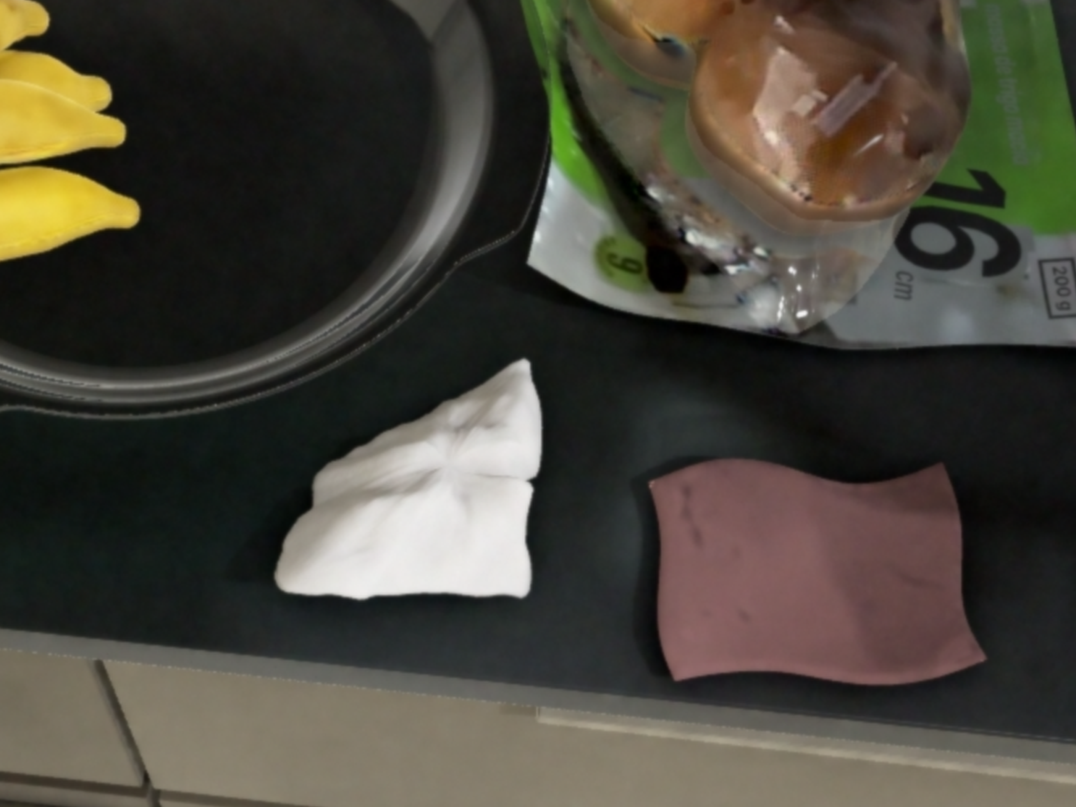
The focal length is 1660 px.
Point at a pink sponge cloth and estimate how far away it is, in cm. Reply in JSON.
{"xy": [891, 599], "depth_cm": 62.3}
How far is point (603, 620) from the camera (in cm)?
62.1
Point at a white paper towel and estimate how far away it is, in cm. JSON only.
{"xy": [483, 440], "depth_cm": 61.5}
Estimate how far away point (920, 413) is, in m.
0.66
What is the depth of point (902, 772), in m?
0.71
